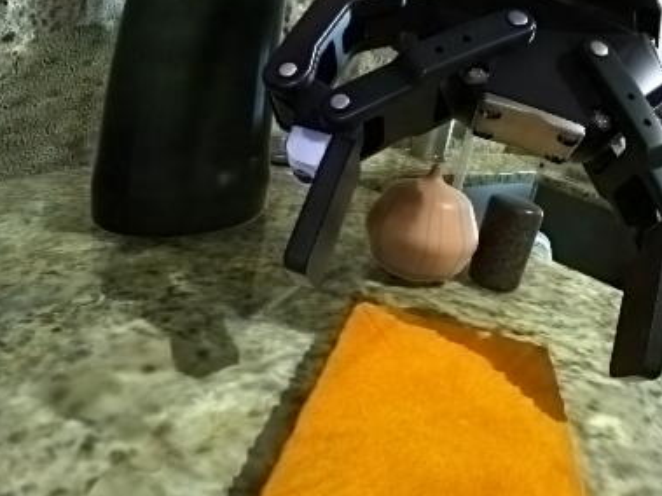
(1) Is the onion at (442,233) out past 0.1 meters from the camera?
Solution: yes
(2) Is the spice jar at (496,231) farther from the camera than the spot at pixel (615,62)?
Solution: yes
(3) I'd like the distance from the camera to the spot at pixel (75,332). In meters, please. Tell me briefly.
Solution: Depth: 0.159 meters.
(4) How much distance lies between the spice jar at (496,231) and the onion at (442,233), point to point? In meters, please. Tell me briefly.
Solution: Approximately 0.034 meters.
